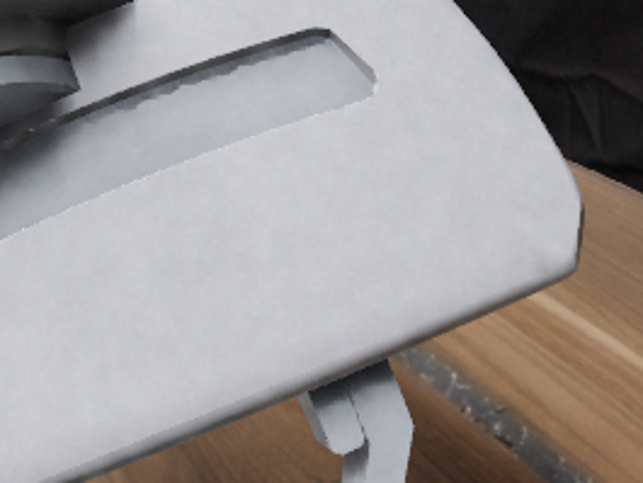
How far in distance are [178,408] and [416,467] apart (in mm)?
244

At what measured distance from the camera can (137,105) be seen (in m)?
0.093

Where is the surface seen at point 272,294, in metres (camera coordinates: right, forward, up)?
(-0.007, 0.086, -0.008)

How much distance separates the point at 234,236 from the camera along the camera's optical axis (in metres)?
0.087

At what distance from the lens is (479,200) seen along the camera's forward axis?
0.308ft

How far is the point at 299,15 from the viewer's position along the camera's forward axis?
0.098 m

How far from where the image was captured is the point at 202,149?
0.304 ft

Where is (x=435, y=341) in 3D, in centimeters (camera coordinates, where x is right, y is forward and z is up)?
(7.2, 36.8, -6.1)

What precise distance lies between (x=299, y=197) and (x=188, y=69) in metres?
0.029

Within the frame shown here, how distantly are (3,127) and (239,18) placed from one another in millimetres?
43

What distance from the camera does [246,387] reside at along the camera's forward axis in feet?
0.270

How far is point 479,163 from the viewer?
0.096 m

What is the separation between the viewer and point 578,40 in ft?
1.652

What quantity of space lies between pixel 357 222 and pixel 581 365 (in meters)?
0.292

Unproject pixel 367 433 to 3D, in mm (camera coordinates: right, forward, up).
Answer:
(7, 90, -30)

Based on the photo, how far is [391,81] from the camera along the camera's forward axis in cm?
9.7

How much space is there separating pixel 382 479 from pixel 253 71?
0.070 m

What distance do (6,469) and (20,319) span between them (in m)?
0.023
